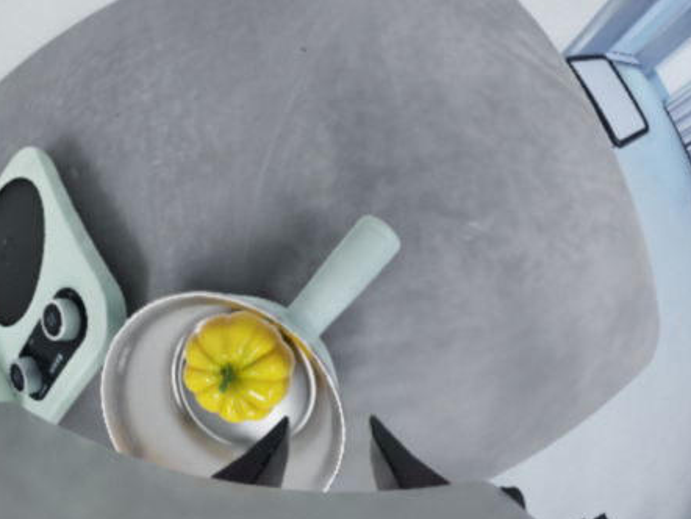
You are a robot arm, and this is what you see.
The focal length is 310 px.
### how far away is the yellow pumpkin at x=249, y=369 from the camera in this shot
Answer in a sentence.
From where the picture was taken, the yellow pumpkin at x=249, y=369 is about 186 millimetres away.

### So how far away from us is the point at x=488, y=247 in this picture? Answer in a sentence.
The camera sees the point at x=488, y=247 at a depth of 269 millimetres.

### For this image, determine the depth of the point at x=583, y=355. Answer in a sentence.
By my estimate, the point at x=583, y=355 is 264 millimetres from the camera.

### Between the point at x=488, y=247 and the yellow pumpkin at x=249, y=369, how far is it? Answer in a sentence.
The real-world distance between the yellow pumpkin at x=249, y=369 and the point at x=488, y=247 is approximately 225 millimetres.

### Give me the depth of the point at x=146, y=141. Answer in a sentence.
In camera coordinates, the point at x=146, y=141 has a depth of 260 millimetres.

